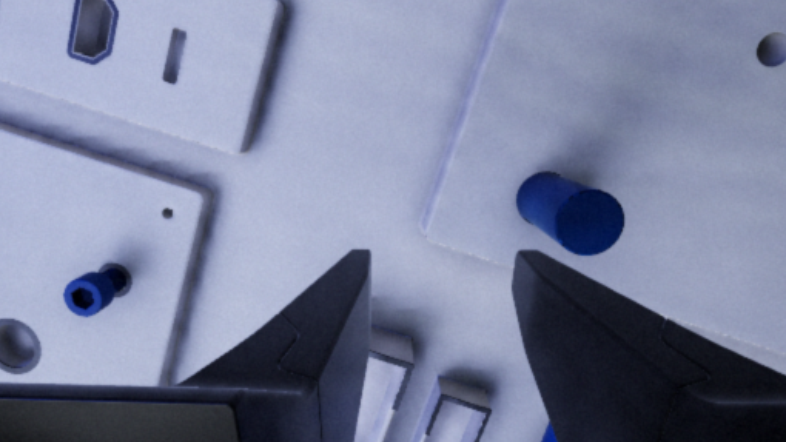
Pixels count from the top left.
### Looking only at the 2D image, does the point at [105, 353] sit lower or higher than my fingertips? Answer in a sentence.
In the 2D image, the point at [105, 353] appears lower than the fingertips.

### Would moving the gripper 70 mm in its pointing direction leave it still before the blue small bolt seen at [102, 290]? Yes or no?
No

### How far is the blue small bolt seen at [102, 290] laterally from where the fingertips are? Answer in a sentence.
The horizontal offset in the image from the tool tip to the blue small bolt seen at [102, 290] is 100 mm to the left.

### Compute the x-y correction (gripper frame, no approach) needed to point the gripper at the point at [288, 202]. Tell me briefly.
Go 45 mm to the left and 12 mm down.

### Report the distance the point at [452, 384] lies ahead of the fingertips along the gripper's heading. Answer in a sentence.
The fingertips would draw level with the point at [452, 384] after a forward move of 45 mm.

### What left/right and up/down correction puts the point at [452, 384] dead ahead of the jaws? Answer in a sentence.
In its own frame, the gripper should go toward the point at [452, 384] by 14 mm to the right and 74 mm down.

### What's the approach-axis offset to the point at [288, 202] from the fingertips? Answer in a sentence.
Moving straight along its axis, the tool tip reaches the level of the point at [288, 202] after 64 mm.

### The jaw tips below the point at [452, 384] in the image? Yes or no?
No.

